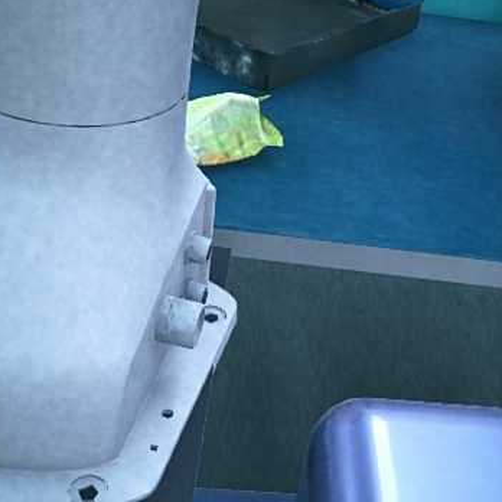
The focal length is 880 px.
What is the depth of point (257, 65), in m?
0.77
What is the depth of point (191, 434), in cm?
42.6
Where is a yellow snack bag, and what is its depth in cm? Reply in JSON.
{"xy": [219, 130], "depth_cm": 66.4}
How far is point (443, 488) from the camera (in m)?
0.41
